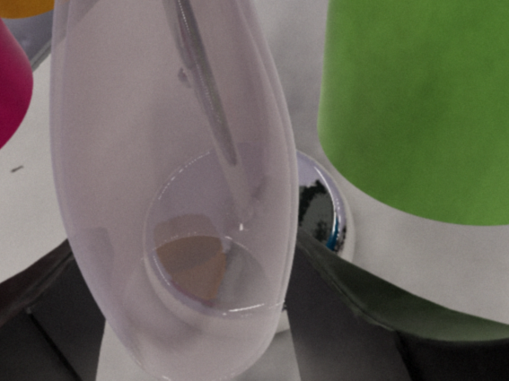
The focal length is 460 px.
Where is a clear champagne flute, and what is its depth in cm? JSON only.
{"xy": [155, 239], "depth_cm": 7.6}
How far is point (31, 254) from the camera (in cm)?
36.1
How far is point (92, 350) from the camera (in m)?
0.12
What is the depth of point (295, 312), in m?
0.13
